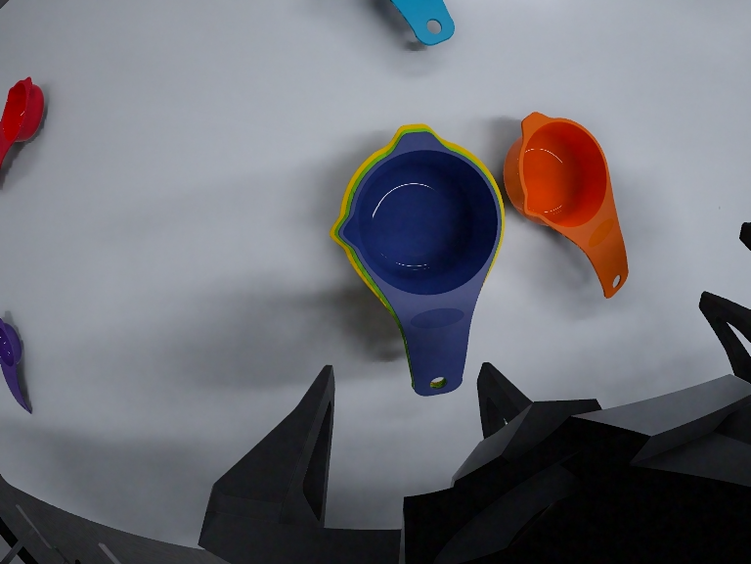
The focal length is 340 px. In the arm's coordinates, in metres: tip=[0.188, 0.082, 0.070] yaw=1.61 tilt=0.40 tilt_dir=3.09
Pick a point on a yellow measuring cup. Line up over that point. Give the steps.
Yellow measuring cup: at (349, 257)
Going straight down, the gripper lands at: (391, 314)
Error right in the image ~ -0.025 m
Error up in the image ~ 0.045 m
Image right, in the arm's axes = (cos(yaw), sin(yaw)) = (cos(1.61), sin(1.61)) = (-0.039, 0.999)
Image up, in the arm's axes = (-sin(yaw), cos(yaw)) = (-0.999, -0.039)
Move = error right * image right + error up * image up = -0.025 * (-0.039, 0.999) + 0.045 * (-0.999, -0.039) = (-0.044, -0.027) m
New position = tip + move = (0.188, 0.082) + (-0.044, -0.027) = (0.144, 0.055) m
Distance to move = sqrt((-0.044)**2 + (-0.027)**2) = 0.052 m
Lined up to begin with (within 0.02 m)? 0.052 >= 0.02, so no
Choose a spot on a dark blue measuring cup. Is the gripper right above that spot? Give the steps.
Dark blue measuring cup: at (448, 222)
Going straight down, the gripper lands at: (391, 314)
Error right in the image ~ 0.033 m
Error up in the image ~ 0.062 m
Image right, in the arm's axes = (cos(yaw), sin(yaw)) = (cos(1.61), sin(1.61)) = (-0.039, 0.999)
Image up, in the arm's axes = (-sin(yaw), cos(yaw)) = (-0.999, -0.039)
Move = error right * image right + error up * image up = 0.033 * (-0.039, 0.999) + 0.062 * (-0.999, -0.039) = (-0.063, 0.031) m
New position = tip + move = (0.188, 0.082) + (-0.063, 0.031) = (0.125, 0.113) m
Distance to move = sqrt((-0.063)**2 + 0.031**2) = 0.070 m
Lined up (within 0.02 m)? 0.070 >= 0.02, so no
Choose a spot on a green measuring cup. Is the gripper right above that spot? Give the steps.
Green measuring cup: at (366, 168)
Going straight down, the gripper lands at: (391, 314)
Error right in the image ~ -0.017 m
Error up in the image ~ 0.088 m
Image right, in the arm's axes = (cos(yaw), sin(yaw)) = (cos(1.61), sin(1.61)) = (-0.039, 0.999)
Image up, in the arm's axes = (-sin(yaw), cos(yaw)) = (-0.999, -0.039)
Move = error right * image right + error up * image up = -0.017 * (-0.039, 0.999) + 0.088 * (-0.999, -0.039) = (-0.087, -0.020) m
New position = tip + move = (0.188, 0.082) + (-0.087, -0.020) = (0.101, 0.062) m
Distance to move = sqrt((-0.087)**2 + (-0.020)**2) = 0.089 m
Lined up (within 0.02 m)? 0.089 >= 0.02, so no
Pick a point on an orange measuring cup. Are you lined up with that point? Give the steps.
Orange measuring cup: at (561, 164)
Going straight down, the gripper lands at: (391, 314)
Error right in the image ~ 0.124 m
Error up in the image ~ 0.107 m
Image right, in the arm's axes = (cos(yaw), sin(yaw)) = (cos(1.61), sin(1.61)) = (-0.039, 0.999)
Image up, in the arm's axes = (-sin(yaw), cos(yaw)) = (-0.999, -0.039)
Move = error right * image right + error up * image up = 0.124 * (-0.039, 0.999) + 0.107 * (-0.999, -0.039) = (-0.112, 0.120) m
New position = tip + move = (0.188, 0.082) + (-0.112, 0.120) = (0.076, 0.202) m
Distance to move = sqrt((-0.112)**2 + 0.120**2) = 0.164 m
Lined up (within 0.02 m)? 0.164 >= 0.02, so no
